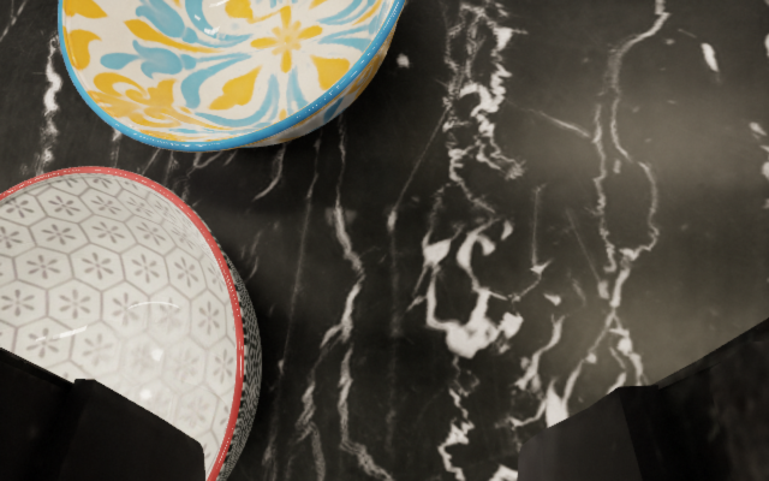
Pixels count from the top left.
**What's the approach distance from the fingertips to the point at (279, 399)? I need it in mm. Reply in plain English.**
Along the gripper's pointing direction, the point at (279, 399) lies ahead of the fingertips by 98 mm.

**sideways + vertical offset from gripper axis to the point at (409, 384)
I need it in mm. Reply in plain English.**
The alignment correction needed for the point at (409, 384) in the gripper's own frame is 9 mm to the right and 45 mm down.

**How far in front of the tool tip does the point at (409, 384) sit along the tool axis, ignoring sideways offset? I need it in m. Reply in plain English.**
The forward offset of the point at (409, 384) from the gripper's fingertips along the tool axis is 0.091 m.

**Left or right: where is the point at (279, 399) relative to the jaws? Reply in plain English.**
Compared with the jaws, the point at (279, 399) is off to the left.

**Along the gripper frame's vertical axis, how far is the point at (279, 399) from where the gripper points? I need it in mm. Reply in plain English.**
The up/down move of the end effector in its own frame that lines it up with the point at (279, 399) is 55 mm down.

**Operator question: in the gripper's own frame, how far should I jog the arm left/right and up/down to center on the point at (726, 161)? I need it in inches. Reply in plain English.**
The in-plane displacement from the gripper axis to the point at (726, 161) amounts to 4.2 in to the right and 1.0 in up.

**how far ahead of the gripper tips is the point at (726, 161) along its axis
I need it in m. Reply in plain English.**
Ignoring sideways offset, the point at (726, 161) is ahead of the fingertips along the approach axis by 0.101 m.

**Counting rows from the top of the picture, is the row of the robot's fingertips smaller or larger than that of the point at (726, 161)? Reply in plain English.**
The row number is larger for the robot's fingertips.

